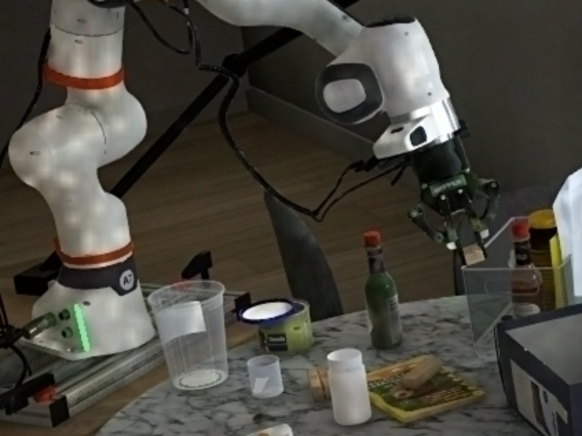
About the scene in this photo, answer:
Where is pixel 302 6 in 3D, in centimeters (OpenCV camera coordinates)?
(1.6, -30.2, 313.8)

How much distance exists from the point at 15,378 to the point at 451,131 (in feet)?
2.924

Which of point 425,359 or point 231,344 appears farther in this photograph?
point 231,344

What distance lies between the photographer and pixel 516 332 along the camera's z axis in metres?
3.005

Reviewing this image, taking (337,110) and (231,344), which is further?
(231,344)

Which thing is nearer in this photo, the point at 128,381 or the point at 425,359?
the point at 425,359

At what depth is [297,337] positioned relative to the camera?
3336 mm

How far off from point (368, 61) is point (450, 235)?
26.7cm

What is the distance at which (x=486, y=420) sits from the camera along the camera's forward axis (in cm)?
297.6

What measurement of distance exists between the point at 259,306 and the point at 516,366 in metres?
0.575

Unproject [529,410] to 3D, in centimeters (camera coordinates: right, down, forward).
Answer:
(31.5, 25.5, 291.7)

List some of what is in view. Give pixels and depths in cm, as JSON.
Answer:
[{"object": "blue lidded tub", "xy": [286, 334], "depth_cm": 333.0}, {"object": "small translucent container", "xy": [264, 370], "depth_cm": 315.9}, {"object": "green bottle", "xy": [380, 315], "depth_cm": 327.4}, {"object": "white pill bottle", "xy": [347, 389], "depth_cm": 300.9}, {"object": "large translucent container", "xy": [202, 328], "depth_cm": 321.4}, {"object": "hot sauce bottle", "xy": [519, 249], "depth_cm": 319.3}]

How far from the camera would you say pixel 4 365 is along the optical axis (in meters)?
3.454

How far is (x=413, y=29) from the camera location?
2988 mm

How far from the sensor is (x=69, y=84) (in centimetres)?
329.3

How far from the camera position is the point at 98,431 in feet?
10.613

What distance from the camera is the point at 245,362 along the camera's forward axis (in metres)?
3.331

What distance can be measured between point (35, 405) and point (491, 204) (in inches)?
29.80
